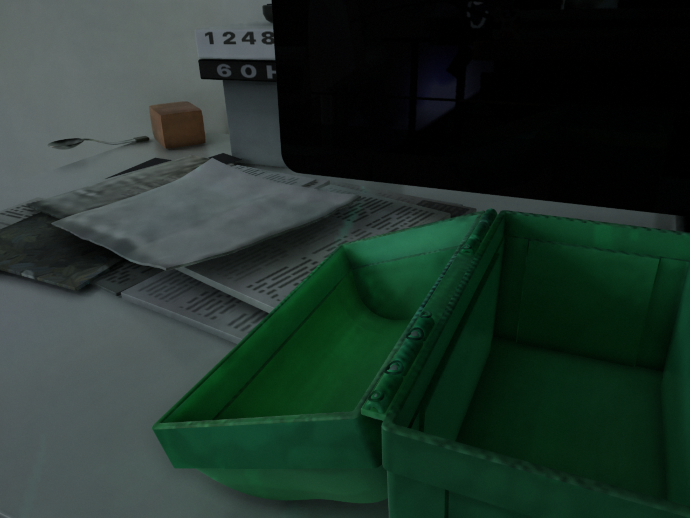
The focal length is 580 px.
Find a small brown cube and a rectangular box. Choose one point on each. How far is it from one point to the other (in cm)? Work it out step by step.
Small brown cube: at (171, 127), depth ≈ 58.1 cm
Rectangular box: at (255, 46), depth ≈ 46.6 cm
Difference in the image plane ≈ 11.0 cm
Depth difference = 58.1 − 46.6 = 11.5 cm
Straight-line distance = √(difference in the image plane² + depth difference²) = √(11.0² + 11.5²) = 15.9 cm
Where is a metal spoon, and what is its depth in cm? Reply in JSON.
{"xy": [74, 142], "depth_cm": 59.5}
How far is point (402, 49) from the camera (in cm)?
32.7
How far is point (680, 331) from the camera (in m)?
0.204
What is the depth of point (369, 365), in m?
0.238
